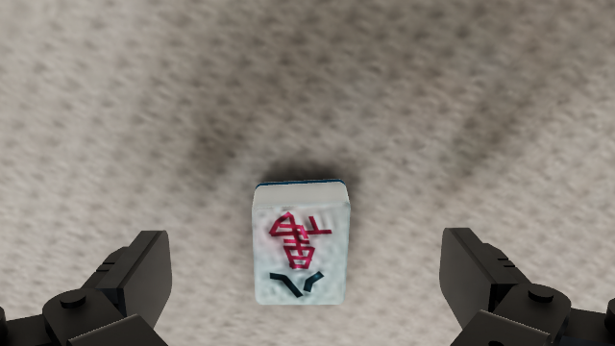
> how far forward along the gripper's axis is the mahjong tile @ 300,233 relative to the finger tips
10 mm in the pointing direction.
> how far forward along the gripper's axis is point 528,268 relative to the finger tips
37 mm in the pointing direction.
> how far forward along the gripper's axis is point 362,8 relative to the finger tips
20 mm in the pointing direction.
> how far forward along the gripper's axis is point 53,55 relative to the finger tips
23 mm in the pointing direction.
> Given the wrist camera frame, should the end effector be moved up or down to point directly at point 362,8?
Go up.
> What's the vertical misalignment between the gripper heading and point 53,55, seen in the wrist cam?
Moving 60 mm up aligns it.
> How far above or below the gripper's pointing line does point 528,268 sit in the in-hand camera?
A correction of 27 mm down.
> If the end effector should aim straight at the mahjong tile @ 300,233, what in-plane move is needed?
Shift it 2 mm to the left and 1 mm up.
